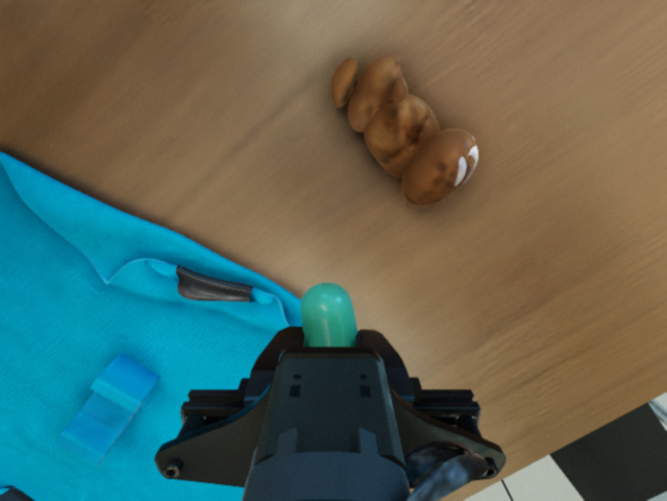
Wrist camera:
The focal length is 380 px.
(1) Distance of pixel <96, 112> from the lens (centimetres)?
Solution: 21.0 cm
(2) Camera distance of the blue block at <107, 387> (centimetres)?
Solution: 22.5 cm
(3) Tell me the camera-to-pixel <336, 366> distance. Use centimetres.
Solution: 9.8 cm
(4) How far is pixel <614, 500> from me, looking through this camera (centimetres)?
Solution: 60.8 cm
